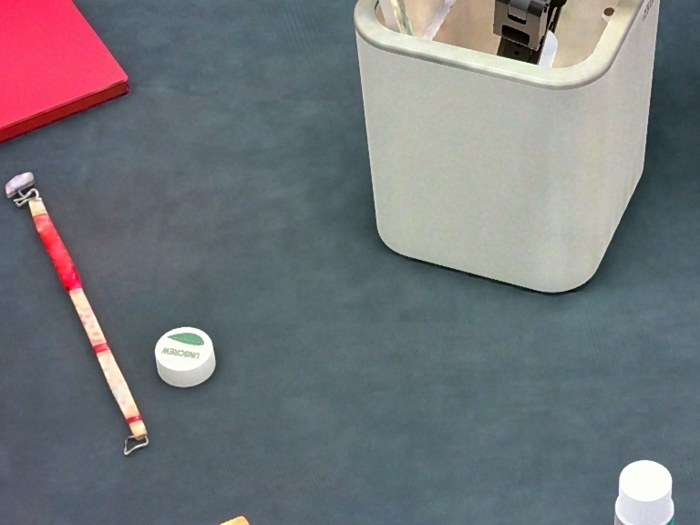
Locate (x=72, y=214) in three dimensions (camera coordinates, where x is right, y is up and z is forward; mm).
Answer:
(-157, 27, 1362)

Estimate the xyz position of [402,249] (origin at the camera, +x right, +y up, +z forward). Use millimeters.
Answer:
(29, 7, 1317)

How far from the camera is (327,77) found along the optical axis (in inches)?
56.26

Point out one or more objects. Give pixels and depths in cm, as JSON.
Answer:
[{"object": "round white bottle cap", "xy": [181, 357], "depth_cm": 126.3}]

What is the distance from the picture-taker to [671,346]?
1267 mm

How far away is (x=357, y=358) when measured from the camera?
1.275 meters

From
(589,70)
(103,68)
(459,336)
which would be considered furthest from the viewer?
(103,68)

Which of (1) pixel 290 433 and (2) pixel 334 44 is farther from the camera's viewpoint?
(2) pixel 334 44

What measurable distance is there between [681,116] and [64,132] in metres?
0.360

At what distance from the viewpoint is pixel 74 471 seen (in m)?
1.233

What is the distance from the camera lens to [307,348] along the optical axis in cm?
128.2

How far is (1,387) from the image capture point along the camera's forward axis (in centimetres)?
127.6

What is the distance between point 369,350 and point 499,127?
147 millimetres

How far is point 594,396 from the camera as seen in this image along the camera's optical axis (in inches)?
49.08

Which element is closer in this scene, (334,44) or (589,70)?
(589,70)

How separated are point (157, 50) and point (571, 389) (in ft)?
1.199

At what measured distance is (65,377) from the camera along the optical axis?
1.278 m

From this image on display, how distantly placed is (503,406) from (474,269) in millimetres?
93
